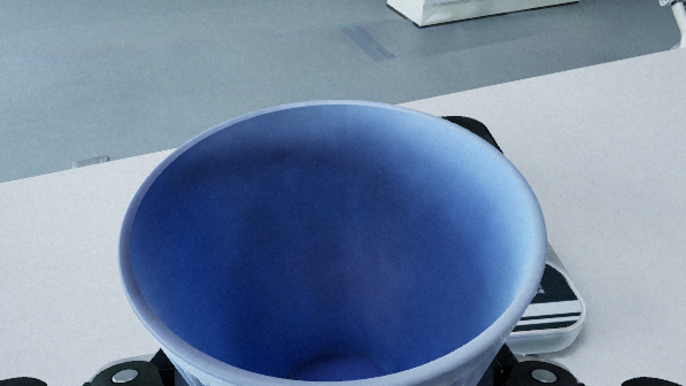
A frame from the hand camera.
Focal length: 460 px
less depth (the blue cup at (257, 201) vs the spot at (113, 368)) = The spot at (113, 368)
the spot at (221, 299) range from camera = 12.8 centimeters
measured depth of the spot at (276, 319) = 15.5 centimeters
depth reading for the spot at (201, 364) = 6.5 centimeters
